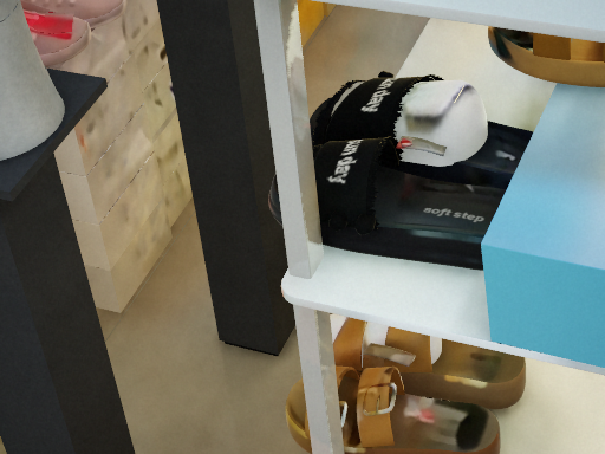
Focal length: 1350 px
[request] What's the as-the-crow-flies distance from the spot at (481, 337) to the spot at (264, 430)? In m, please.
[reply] Around 1.12 m.
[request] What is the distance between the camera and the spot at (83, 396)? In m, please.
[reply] Around 1.69 m.
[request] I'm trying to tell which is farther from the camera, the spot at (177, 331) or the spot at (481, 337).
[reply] The spot at (177, 331).
